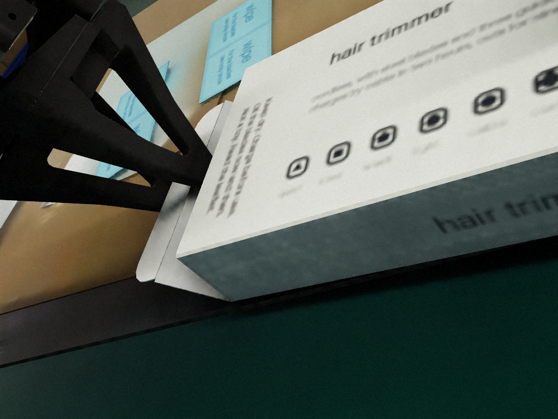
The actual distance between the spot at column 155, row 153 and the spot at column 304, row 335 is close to 4 in.
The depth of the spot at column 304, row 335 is 8 in.
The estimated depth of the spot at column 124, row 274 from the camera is 12 in.
